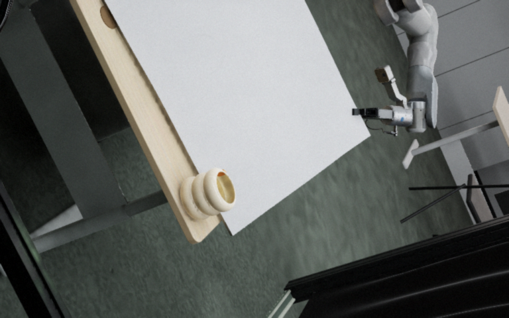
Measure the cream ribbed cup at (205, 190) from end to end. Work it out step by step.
Physical size ≈ 10.2 cm
Endpoints: (199, 173), (216, 215)
Apparent size = sqrt((216 - 199)^2 + (215 - 173)^2) = 45 px
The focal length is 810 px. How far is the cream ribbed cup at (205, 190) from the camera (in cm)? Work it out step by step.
Distance = focal length * physical size / apparent size = 810 * 10.2 / 45 = 183.6 cm
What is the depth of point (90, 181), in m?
2.081
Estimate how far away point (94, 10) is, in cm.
181.4
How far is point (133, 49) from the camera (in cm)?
187.4
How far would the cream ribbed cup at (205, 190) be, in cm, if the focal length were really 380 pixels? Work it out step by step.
Distance = focal length * physical size / apparent size = 380 * 10.2 / 45 = 86.1 cm
